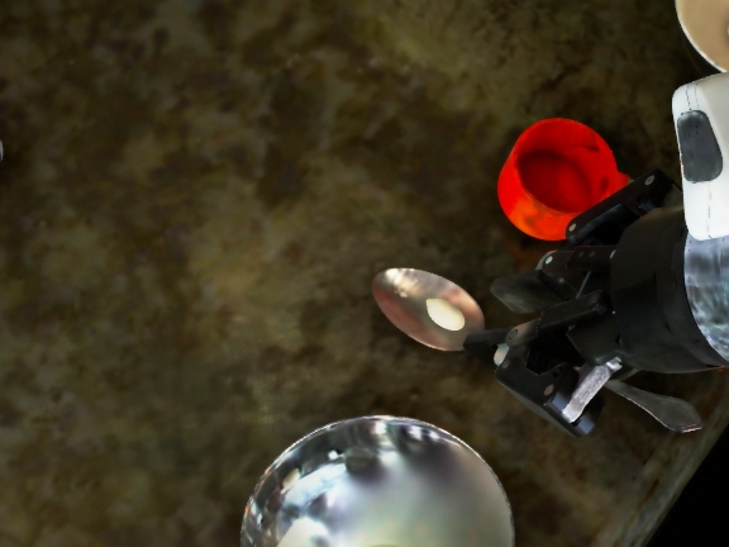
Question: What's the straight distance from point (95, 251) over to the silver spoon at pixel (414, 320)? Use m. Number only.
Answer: 0.17

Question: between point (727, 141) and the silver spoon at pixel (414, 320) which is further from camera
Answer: silver spoon at pixel (414, 320)

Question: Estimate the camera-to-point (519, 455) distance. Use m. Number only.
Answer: 1.41

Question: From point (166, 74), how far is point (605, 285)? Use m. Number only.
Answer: 0.30

